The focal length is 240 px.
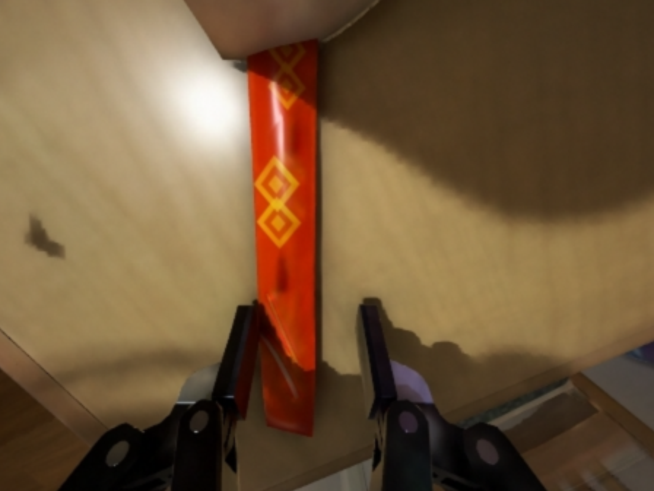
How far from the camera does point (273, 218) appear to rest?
96mm

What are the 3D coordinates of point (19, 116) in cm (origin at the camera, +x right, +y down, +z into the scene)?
(-11.6, -4.9, 8.5)

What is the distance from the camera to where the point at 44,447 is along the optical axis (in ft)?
3.53

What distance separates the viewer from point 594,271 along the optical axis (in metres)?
0.12

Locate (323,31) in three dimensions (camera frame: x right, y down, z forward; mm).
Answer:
(-2, -72, 81)

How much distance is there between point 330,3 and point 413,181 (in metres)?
0.07

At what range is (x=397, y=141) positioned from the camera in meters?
0.10

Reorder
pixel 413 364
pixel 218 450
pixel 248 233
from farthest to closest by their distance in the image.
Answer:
pixel 413 364 > pixel 248 233 > pixel 218 450

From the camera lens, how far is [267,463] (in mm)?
146

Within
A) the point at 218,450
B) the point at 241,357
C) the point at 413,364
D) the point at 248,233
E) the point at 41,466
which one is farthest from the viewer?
the point at 41,466

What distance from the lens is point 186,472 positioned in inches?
2.31

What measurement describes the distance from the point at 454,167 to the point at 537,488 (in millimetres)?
100

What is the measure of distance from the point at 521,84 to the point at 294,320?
131 mm

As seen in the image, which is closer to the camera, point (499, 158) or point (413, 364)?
point (499, 158)

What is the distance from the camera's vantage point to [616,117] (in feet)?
0.34

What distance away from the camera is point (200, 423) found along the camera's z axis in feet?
0.22

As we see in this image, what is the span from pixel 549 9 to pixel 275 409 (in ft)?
0.66

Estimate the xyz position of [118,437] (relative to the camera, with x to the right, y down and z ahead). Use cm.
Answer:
(-5.6, 5.1, 6.3)

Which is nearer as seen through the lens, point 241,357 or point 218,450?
point 218,450

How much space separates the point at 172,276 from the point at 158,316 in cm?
2.3

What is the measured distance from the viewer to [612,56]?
3.85 inches

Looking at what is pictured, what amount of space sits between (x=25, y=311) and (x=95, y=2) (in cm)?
13.3

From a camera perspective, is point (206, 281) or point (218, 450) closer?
point (218, 450)
